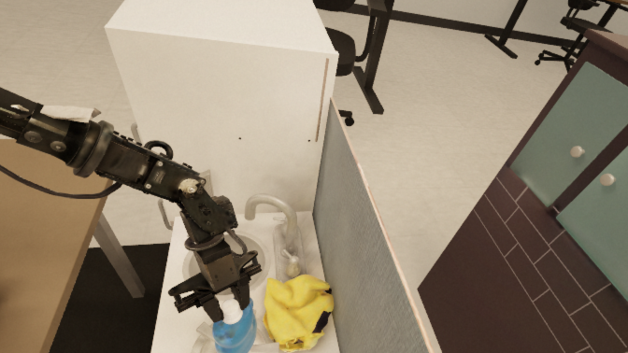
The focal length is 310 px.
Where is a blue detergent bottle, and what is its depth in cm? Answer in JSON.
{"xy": [234, 336], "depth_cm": 38.7}
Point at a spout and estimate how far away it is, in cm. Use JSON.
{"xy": [275, 202], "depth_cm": 54.2}
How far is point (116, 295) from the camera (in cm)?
101.0
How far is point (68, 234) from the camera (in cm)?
49.2
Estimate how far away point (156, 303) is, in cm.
101.9
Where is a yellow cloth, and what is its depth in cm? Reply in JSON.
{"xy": [290, 304], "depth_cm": 55.2}
